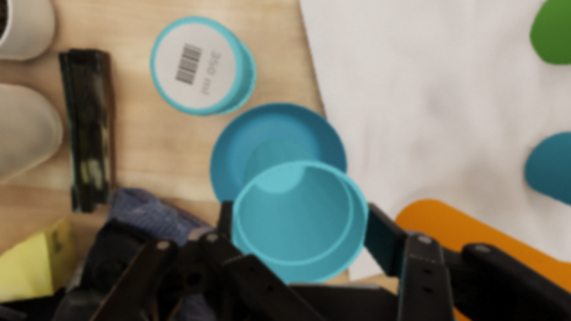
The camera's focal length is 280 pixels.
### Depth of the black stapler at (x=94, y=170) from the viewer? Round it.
0.24 m

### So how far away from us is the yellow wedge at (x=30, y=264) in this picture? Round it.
0.24 m

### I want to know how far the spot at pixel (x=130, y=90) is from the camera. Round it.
0.25 m

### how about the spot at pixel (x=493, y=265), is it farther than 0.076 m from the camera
Yes

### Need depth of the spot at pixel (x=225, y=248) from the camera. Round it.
0.10 m

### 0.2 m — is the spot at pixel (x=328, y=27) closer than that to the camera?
No

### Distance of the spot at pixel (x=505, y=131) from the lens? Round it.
0.30 m

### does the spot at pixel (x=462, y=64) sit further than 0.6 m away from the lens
No

